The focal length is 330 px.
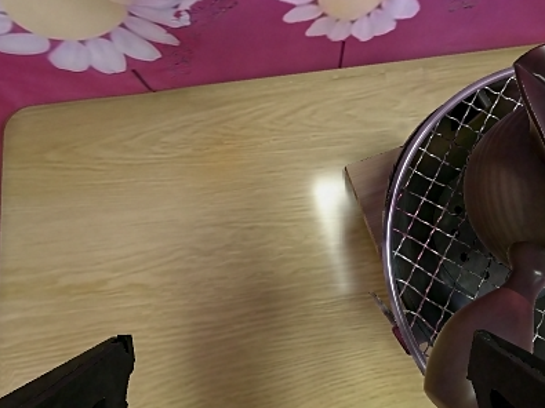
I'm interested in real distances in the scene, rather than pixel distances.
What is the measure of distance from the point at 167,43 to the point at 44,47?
0.099 m

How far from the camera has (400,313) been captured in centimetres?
19.5

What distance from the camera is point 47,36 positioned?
0.916 ft

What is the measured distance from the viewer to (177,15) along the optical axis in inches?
11.08

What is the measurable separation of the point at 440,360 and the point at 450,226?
184mm

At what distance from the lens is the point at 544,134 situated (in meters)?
0.120

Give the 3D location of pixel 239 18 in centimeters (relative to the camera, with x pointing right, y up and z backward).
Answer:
(-2.6, 17.2, -29.2)

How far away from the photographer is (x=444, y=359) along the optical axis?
0.128 meters

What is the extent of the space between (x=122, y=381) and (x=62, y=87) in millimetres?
394

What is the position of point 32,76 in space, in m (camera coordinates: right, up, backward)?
(-0.237, 0.133, -0.354)

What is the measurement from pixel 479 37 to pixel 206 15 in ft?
1.044

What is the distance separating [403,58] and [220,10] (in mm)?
248

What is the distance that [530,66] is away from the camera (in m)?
0.126

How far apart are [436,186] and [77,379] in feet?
0.936

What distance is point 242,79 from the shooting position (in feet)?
1.363

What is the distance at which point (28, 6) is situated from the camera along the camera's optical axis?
248 mm

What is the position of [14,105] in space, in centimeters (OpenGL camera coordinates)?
(-29.5, 12.1, -41.6)

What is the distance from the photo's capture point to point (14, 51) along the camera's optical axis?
296 millimetres
